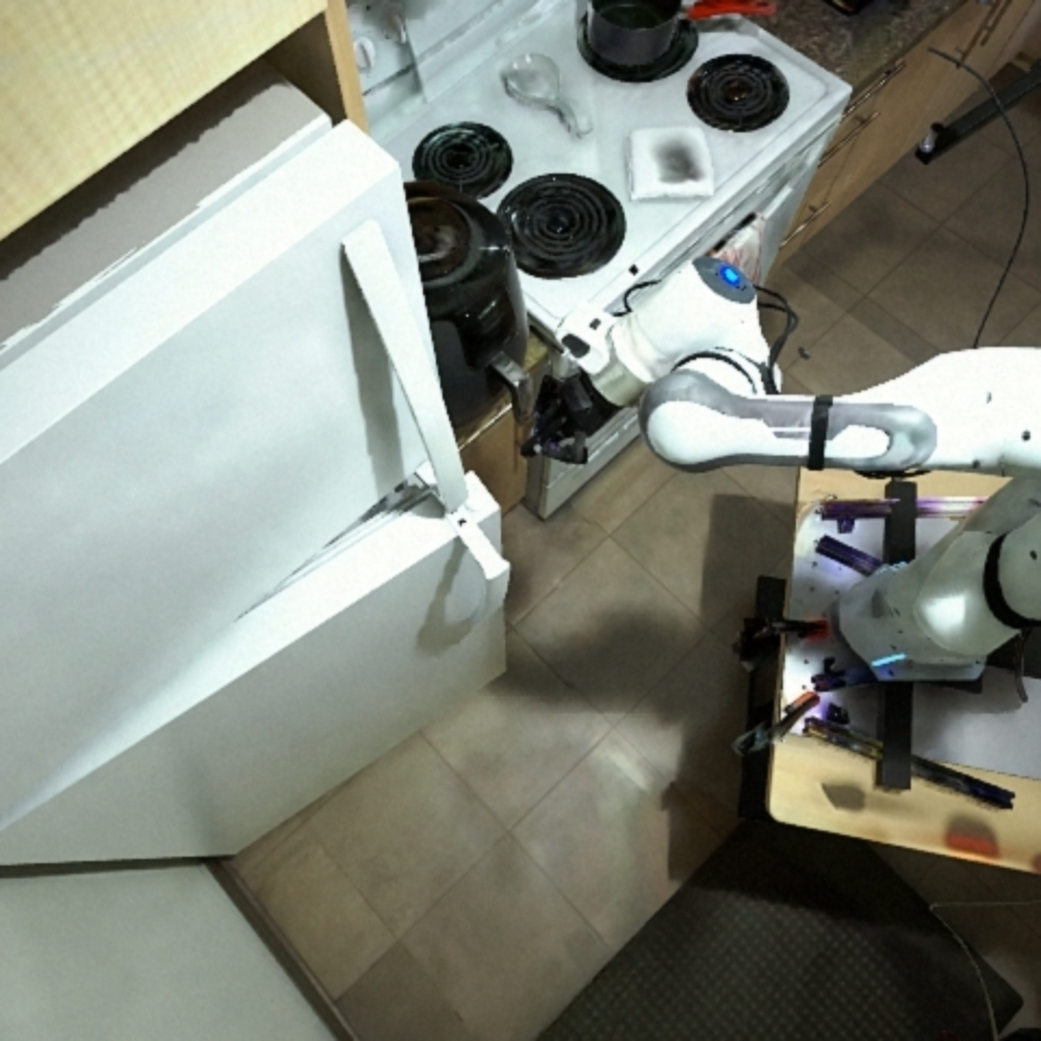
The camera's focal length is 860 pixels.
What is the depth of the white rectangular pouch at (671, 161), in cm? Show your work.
Physical size: about 14.4 cm
Endpoints: (629, 163), (710, 160)
Apparent size = sqrt((710 - 629)^2 + (163 - 160)^2) = 81 px
Distance = focal length * physical size / apparent size = 860 * 14.4 / 81 = 152.9 cm
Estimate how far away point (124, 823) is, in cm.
123.9
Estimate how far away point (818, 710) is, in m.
1.342
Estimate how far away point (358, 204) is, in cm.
63.1
